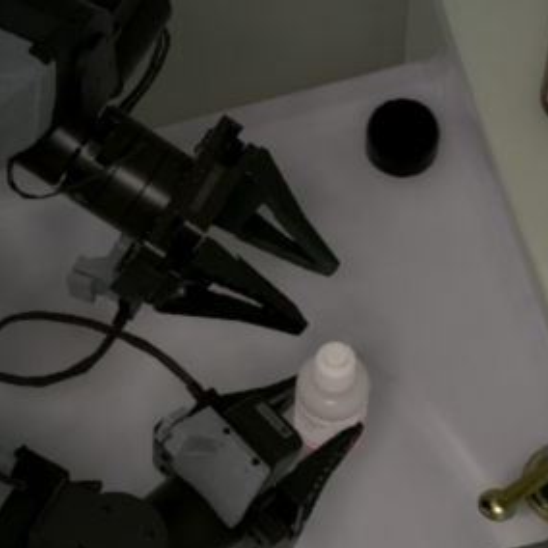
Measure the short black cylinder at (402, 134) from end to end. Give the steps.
Actual size ≈ 5.4 cm
Endpoints: (402, 98), (402, 177)
Size in the image = 177 - 98 = 79 px
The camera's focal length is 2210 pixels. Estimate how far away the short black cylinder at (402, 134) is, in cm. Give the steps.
Depth = focal length · actual size / size in the image = 2210 · 5.4 / 79 = 151.1 cm
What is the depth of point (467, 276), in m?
1.481
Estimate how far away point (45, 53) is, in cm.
109.1
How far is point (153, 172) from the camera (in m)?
1.195
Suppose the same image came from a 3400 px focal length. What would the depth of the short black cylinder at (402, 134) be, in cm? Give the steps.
Depth = focal length · actual size / size in the image = 3400 · 5.4 / 79 = 232.4 cm
